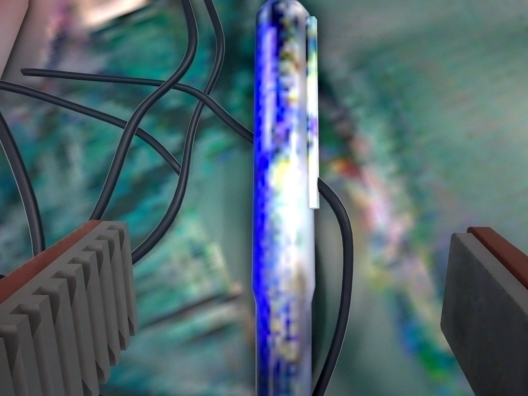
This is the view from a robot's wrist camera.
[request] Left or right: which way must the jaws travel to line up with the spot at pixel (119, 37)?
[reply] left
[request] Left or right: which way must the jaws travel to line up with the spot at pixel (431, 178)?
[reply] right
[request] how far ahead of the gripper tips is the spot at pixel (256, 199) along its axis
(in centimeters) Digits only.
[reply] 4
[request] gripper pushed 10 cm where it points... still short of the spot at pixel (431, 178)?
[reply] no
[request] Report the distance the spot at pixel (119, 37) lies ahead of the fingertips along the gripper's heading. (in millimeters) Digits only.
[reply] 67
